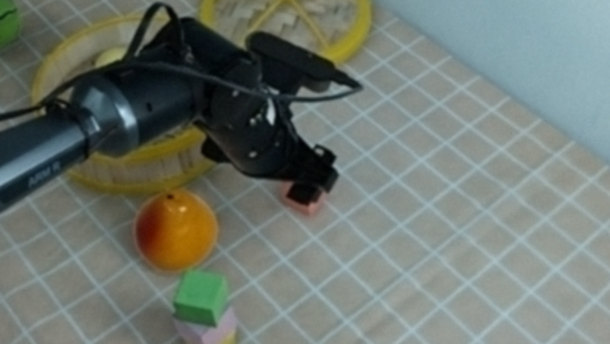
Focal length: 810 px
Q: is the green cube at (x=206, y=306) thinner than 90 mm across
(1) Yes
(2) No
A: 1
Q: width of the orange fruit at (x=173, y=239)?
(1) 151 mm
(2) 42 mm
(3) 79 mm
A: 3
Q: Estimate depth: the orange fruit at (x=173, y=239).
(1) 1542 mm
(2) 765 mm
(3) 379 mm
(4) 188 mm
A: 2
